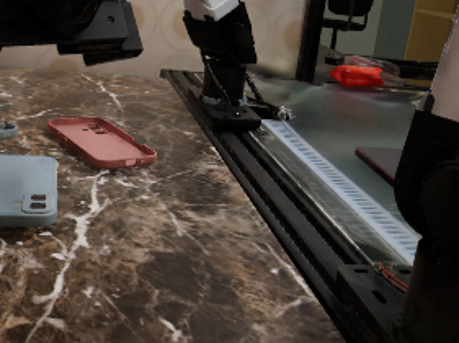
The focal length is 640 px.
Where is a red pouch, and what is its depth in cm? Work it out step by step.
Pixel: (356, 79)
Opposite edges: (330, 75), (378, 75)
Size in the image = 378 − 330 = 48 px
Physical size ≈ 9.5 cm
Depth = focal length × physical size / size in the image = 640 × 9.5 / 48 = 126.7 cm
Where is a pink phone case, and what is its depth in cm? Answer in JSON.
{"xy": [77, 136], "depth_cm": 75.0}
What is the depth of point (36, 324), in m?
0.388
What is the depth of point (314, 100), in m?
1.101
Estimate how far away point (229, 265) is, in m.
0.491
